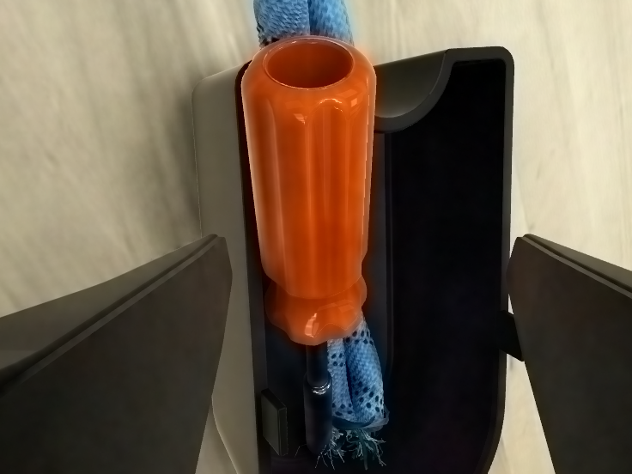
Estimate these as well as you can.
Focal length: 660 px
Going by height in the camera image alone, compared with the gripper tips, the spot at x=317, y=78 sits higher.
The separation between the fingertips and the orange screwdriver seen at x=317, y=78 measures 53 mm.
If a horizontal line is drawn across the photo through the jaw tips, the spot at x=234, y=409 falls below it.
